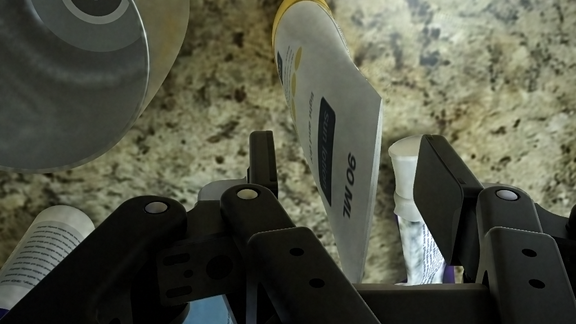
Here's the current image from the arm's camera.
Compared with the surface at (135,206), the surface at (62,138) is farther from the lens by 87 mm.
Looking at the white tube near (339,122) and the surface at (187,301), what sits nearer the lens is the surface at (187,301).
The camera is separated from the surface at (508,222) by 119 mm.
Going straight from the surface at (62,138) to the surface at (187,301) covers 108 mm.
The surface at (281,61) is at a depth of 230 mm.
